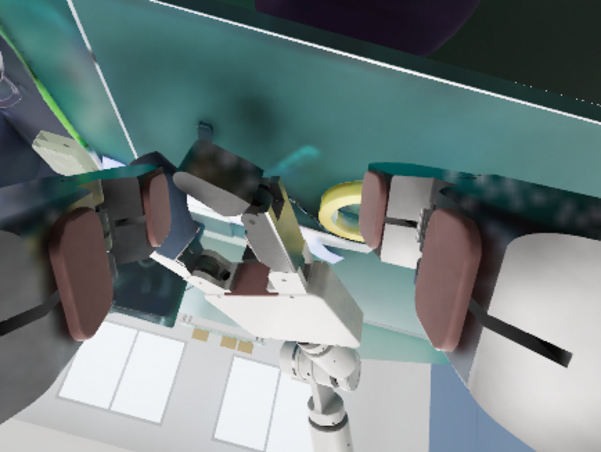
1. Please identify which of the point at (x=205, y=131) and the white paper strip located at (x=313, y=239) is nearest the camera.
The point at (x=205, y=131)
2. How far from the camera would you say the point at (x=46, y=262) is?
5.0 centimetres
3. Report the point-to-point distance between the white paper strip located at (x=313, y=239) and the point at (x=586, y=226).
41.5 centimetres
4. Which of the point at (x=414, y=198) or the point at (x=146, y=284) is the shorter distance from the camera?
The point at (x=414, y=198)
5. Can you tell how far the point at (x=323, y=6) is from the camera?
43.2 centimetres
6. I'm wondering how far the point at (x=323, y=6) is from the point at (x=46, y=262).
49.1 centimetres
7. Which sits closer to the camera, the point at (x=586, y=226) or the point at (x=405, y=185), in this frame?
The point at (x=586, y=226)
